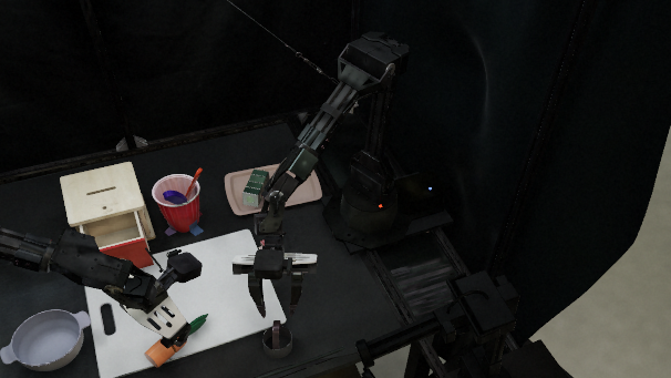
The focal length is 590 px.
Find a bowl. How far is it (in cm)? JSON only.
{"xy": [47, 334], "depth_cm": 113.9}
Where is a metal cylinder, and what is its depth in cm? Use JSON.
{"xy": [275, 331], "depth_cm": 110.7}
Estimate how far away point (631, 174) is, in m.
0.86
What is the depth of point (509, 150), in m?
1.03
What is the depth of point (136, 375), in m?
1.11
